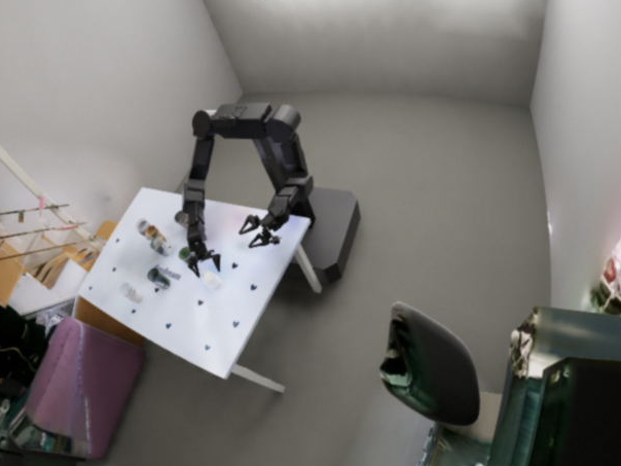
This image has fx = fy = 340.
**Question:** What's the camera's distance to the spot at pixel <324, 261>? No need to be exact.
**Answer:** 2.0 m

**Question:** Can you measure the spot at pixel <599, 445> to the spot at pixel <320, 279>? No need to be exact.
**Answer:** 1.8 m

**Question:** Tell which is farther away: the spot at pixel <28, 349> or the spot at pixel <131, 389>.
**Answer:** The spot at pixel <131, 389>

